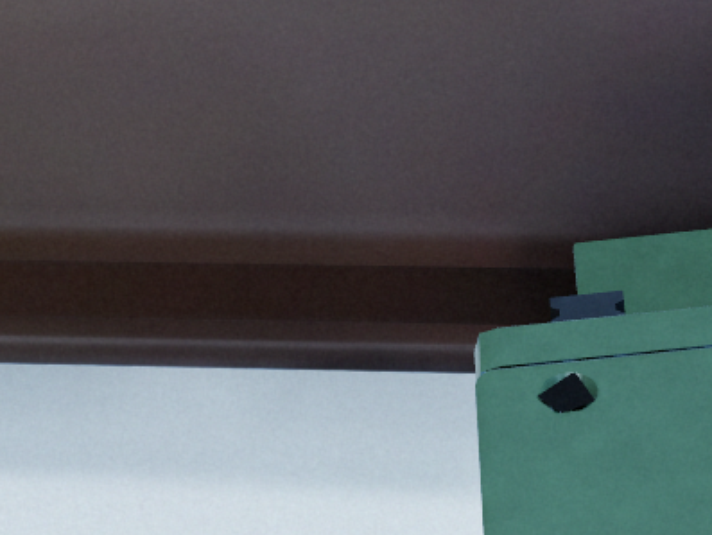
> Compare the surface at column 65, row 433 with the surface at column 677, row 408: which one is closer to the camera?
The surface at column 677, row 408.
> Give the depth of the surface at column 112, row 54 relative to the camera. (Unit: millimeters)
464 mm.
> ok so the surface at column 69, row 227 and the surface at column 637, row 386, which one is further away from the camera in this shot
The surface at column 69, row 227.
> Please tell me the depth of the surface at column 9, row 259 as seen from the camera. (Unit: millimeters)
462 mm.
